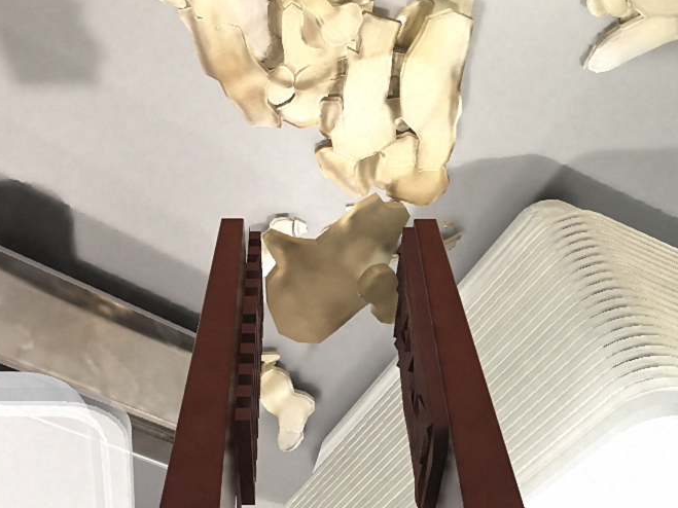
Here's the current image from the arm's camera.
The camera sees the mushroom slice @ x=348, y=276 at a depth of 0.15 m.
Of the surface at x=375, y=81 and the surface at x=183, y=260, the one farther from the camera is the surface at x=183, y=260.
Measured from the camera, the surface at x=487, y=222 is 0.37 m away.
